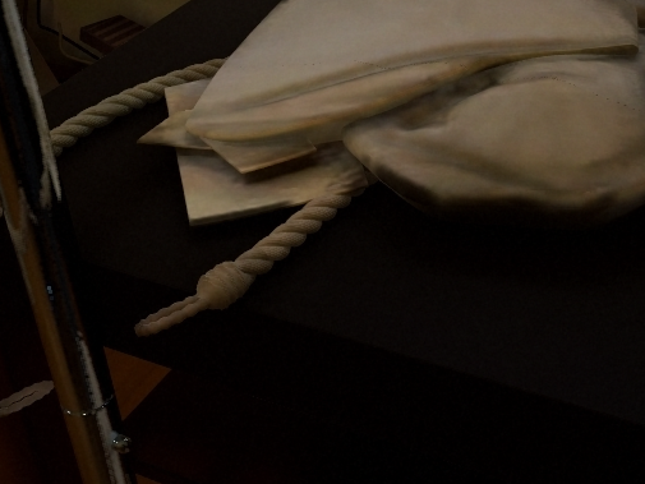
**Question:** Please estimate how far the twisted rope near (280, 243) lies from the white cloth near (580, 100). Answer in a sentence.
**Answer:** The Euclidean distance from the twisted rope near (280, 243) to the white cloth near (580, 100) measures 0.140 m.

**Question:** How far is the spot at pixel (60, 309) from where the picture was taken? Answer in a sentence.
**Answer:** Relative to the camera, the spot at pixel (60, 309) sits at a depth of 0.440 m.

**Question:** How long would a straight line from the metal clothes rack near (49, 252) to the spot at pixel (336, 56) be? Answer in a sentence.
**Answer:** A straight line from the metal clothes rack near (49, 252) to the spot at pixel (336, 56) would be 0.164 m long.

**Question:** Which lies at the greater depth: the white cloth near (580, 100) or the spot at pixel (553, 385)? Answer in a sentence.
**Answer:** Between the white cloth near (580, 100) and the spot at pixel (553, 385), the more distant from the lens is the white cloth near (580, 100).

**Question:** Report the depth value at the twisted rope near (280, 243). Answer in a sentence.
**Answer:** In camera coordinates, the twisted rope near (280, 243) has a depth of 0.431 m.

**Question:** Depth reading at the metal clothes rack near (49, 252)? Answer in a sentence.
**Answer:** Measured from the camera, the metal clothes rack near (49, 252) is 0.423 m away.

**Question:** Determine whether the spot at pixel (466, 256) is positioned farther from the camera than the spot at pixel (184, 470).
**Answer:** No

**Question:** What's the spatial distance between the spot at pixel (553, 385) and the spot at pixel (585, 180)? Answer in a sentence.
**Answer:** A straight line from the spot at pixel (553, 385) to the spot at pixel (585, 180) would be 0.087 m long.

